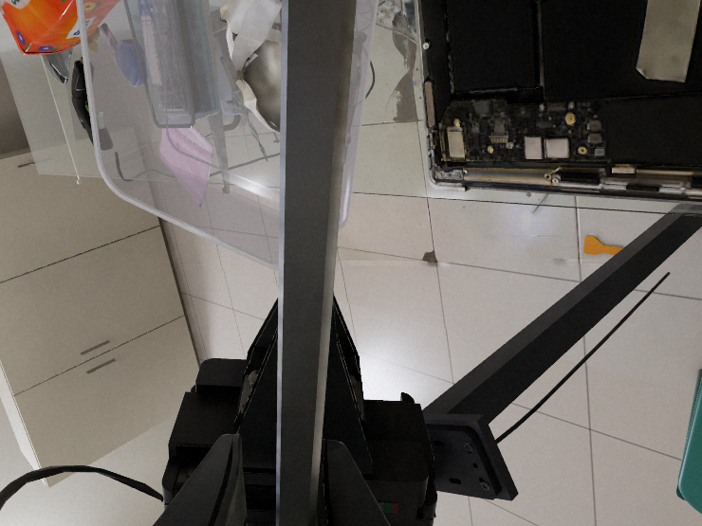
estimated depth of pixel (427, 454) (cm) = 22.7
farther object (the beige strip @ (660, 22) | the white crumpled tissue @ (248, 25)) = white crumpled tissue
sensor-to-pixel (681, 89) distance (cm) = 33.1
pixel (281, 522) camera range (cm) = 6.4
viewer distance to the opened laptop chassis @ (639, 140) (cm) = 35.1
pixel (492, 85) range from camera (cm) = 40.4
depth at pixel (447, 336) (cm) = 176.7
range to pixel (695, 323) (cm) = 127.0
